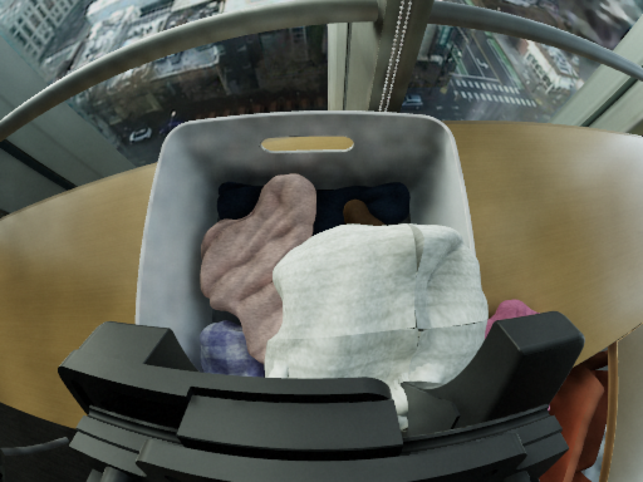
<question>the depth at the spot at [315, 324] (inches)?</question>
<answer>4.7</answer>
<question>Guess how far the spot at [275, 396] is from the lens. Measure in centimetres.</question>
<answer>3.6</answer>
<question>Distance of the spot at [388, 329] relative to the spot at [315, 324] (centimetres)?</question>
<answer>3.0</answer>
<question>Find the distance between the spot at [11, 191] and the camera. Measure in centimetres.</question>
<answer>48.2</answer>
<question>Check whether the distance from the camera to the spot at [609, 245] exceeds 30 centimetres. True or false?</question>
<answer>True</answer>
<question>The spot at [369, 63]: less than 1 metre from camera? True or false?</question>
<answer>True</answer>
